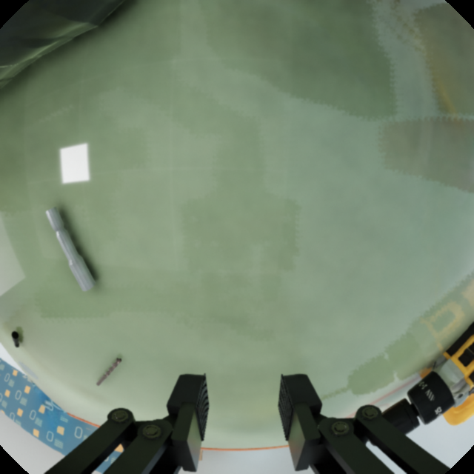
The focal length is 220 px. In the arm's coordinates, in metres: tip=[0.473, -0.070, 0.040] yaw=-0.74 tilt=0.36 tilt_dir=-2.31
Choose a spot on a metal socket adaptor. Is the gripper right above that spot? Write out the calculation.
Metal socket adaptor: pixel (81, 275)
Where the gripper would land: (242, 335)
Offset right in the picture ≈ -0.066 m
Offset up in the picture ≈ 0.033 m
Picture right, in the arm's axes = (cos(yaw), sin(yaw)) = (cos(-0.74), sin(-0.74)) = (0.738, -0.674)
Picture up, in the arm's axes = (-sin(yaw), cos(yaw)) = (0.674, 0.738)
Move = offset right * picture right + offset up * picture up = -0.066 * (0.738, -0.674) + 0.033 * (0.674, 0.738) = (-0.026, 0.069) m
New position = tip + move = (0.473, -0.070) + (-0.026, 0.069) = (0.447, -0.001) m
Length of the move = sqrt((-0.026)^2 + 0.069^2) = 0.074 m
Lined up (within 0.02 m)? 0.074 >= 0.02, so no
